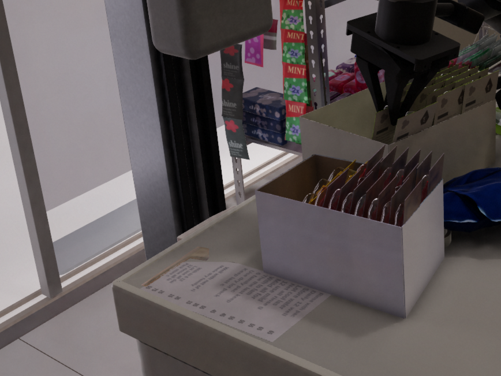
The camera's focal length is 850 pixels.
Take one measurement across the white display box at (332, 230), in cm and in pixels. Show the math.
Physical span: about 17.8 cm
Edges: (257, 216), (444, 252)
Span in pixels = sqrt((444 - 257)^2 + (252 - 216)^2) = 190 px
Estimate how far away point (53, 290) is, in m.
2.29
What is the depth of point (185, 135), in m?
1.31
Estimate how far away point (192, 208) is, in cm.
133.3
